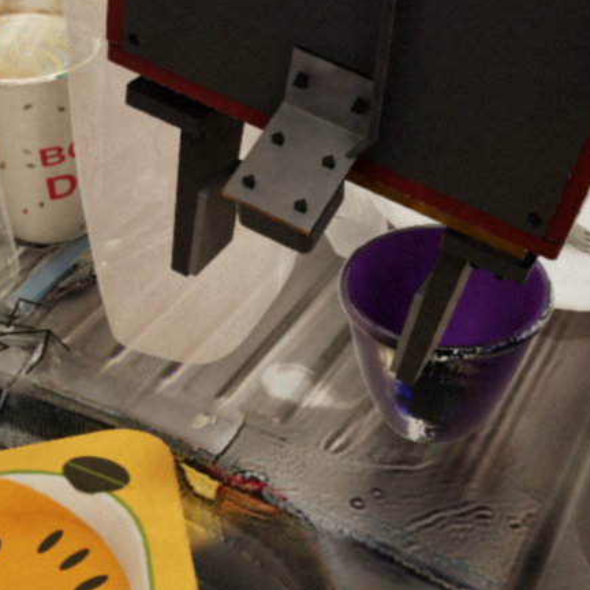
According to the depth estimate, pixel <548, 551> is 0.417 m from the camera.
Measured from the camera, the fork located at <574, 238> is 0.597 m away.
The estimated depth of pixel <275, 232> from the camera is 0.281 m.
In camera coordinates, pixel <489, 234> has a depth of 0.285 m.
